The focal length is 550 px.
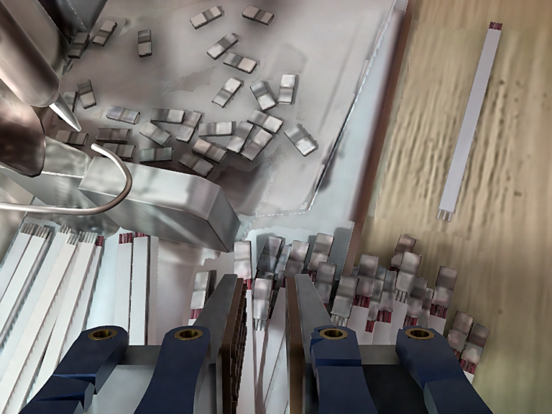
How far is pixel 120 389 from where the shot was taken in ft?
0.373

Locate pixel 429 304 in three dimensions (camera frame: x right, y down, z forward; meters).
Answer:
(0.057, 0.036, 0.203)

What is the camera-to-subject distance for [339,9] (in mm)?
268

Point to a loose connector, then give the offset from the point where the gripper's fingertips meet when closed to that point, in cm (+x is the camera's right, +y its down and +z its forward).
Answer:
(100, 36), offset (-8.6, -12.0, 10.1)

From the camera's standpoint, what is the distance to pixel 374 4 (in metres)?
0.267

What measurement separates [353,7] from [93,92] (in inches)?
5.26

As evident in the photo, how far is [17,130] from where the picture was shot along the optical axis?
0.173 meters

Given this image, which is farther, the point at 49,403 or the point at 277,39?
the point at 277,39

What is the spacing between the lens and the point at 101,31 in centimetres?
27.9

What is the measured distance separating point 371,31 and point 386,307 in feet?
0.442

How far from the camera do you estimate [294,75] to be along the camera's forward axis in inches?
9.93

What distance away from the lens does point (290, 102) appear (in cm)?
24.7

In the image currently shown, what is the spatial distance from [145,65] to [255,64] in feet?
0.185

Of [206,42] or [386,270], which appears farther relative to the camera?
[206,42]

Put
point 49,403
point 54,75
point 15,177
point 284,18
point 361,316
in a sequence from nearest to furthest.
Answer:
point 49,403 < point 54,75 < point 361,316 < point 15,177 < point 284,18

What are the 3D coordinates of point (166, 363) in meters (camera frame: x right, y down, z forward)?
(-0.021, 0.029, 0.103)

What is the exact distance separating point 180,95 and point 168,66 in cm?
1.9

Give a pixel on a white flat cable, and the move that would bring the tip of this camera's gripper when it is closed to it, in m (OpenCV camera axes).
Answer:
(124,299), offset (-0.059, 0.005, 0.047)

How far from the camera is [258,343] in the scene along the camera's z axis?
198 millimetres
